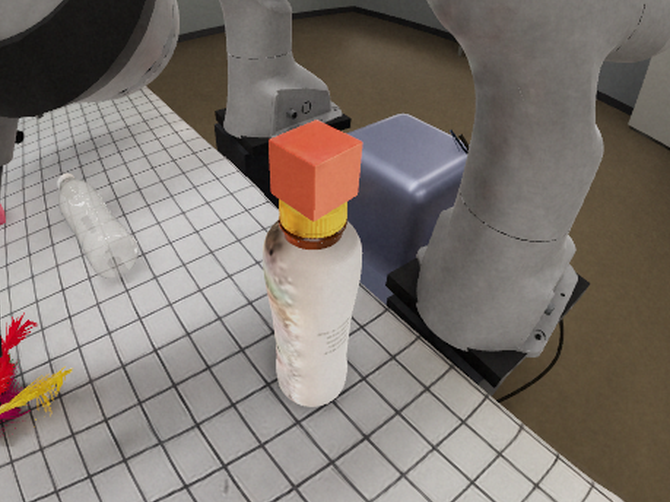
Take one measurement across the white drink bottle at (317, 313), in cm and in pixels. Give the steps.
Physical size ≈ 5.3 cm
Edges: (271, 313), (351, 313)
Size in pixels = 351 - 271 = 80 px
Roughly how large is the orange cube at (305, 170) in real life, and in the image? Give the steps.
Physical size ≈ 4.8 cm
Edges: (270, 170), (360, 170)
Size in pixels = 360 - 270 = 90 px
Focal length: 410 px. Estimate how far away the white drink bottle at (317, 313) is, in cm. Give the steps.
Depth = focal length × physical size / size in pixels = 410 × 5.3 / 80 = 27.2 cm
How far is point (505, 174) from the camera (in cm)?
28.3
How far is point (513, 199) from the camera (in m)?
0.288
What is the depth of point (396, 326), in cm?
41.6
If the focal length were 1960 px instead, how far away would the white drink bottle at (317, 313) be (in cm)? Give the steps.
Depth = focal length × physical size / size in pixels = 1960 × 5.3 / 80 = 129.8 cm
